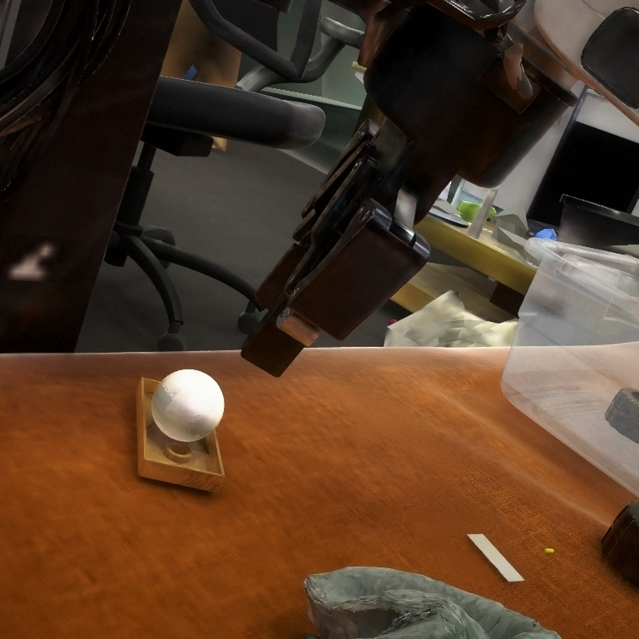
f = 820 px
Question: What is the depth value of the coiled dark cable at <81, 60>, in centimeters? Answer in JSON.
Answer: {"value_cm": 42.6}

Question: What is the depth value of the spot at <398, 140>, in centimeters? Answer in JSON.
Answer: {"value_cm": 34.0}

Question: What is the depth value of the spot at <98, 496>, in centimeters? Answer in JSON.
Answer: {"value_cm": 35.8}

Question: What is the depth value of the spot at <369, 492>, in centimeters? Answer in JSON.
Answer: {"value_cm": 45.8}

